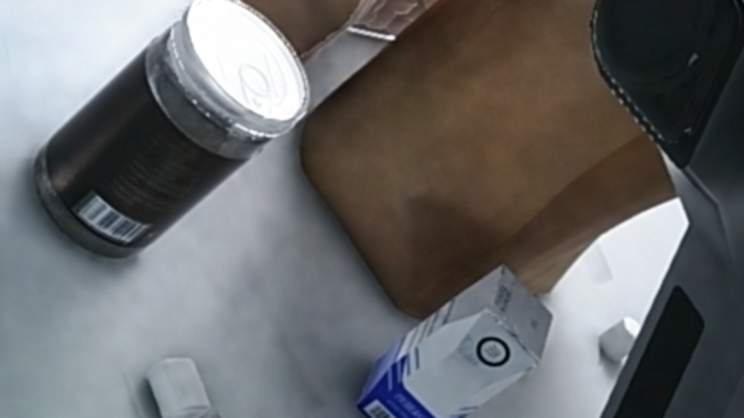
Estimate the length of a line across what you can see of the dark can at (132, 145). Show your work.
Real size ≈ 7.3 cm
Edge pixels: (89, 98), (192, 209)
Size in pixels = √((192 − 89)² + (209 − 98)²) = 151 px
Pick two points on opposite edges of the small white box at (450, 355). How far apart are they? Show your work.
Real size ≈ 5.5 cm
Edge pixels: (424, 320), (485, 402)
Size in pixels = √((485 − 424)² + (402 − 320)²) = 102 px
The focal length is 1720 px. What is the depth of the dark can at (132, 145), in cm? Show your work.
Depth = focal length × real size / size in pixels = 1720 × 7.3 / 151 = 83.2 cm
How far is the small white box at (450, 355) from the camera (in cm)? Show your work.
Depth = focal length × real size / size in pixels = 1720 × 5.5 / 102 = 92.7 cm
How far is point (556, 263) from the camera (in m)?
1.10
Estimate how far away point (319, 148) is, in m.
1.02
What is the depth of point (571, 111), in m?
0.94
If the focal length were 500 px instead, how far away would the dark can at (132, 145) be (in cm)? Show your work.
Depth = focal length × real size / size in pixels = 500 × 7.3 / 151 = 24.2 cm
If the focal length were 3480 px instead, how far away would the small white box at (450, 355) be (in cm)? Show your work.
Depth = focal length × real size / size in pixels = 3480 × 5.5 / 102 = 187.6 cm
